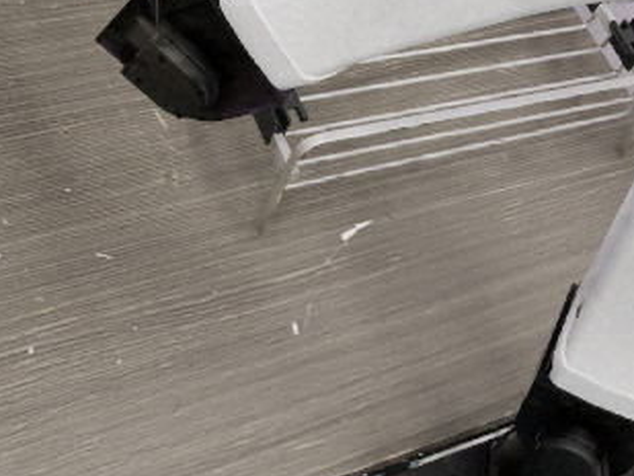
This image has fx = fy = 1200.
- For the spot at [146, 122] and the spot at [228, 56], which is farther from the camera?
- The spot at [146, 122]
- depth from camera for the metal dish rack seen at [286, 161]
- 28.4 inches
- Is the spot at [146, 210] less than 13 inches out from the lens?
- No
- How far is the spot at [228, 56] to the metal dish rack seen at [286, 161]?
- 8.7 inches
